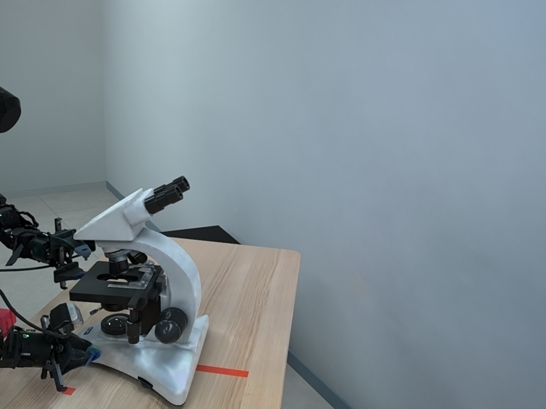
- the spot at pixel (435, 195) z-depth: 4.7 feet
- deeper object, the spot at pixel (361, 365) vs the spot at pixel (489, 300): the spot at pixel (361, 365)
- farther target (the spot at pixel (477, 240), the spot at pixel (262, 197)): the spot at pixel (262, 197)
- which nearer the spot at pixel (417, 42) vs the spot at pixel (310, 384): the spot at pixel (417, 42)
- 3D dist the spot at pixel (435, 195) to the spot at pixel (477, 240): 0.6 feet
